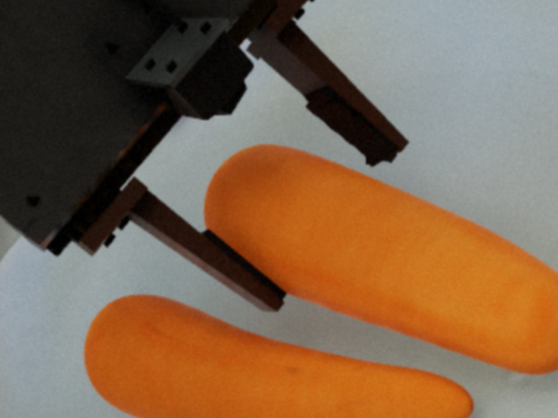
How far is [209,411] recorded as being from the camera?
28.8cm

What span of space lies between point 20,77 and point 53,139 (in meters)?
0.021

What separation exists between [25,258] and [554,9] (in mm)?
341

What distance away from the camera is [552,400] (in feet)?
0.786

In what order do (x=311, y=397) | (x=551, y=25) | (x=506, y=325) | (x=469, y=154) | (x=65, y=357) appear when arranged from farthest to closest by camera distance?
(x=65, y=357), (x=551, y=25), (x=469, y=154), (x=311, y=397), (x=506, y=325)

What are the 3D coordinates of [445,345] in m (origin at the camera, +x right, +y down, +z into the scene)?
(0.048, 0.039, 0.248)

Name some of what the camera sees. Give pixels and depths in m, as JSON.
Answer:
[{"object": "orange carrot", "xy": [538, 321], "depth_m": 0.225}]

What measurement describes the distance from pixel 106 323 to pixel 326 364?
0.099 m

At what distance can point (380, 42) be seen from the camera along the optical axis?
436mm

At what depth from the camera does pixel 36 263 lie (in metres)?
0.523

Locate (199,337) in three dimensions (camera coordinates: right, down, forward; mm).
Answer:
(-28, 44, 300)

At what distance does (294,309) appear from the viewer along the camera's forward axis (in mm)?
339

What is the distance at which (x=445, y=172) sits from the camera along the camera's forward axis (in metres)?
0.336

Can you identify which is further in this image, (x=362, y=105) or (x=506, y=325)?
(x=362, y=105)

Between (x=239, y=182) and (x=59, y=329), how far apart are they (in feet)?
0.599

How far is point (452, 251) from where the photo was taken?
24.9 centimetres

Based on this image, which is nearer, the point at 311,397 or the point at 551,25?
the point at 311,397

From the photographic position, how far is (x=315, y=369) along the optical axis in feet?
0.880
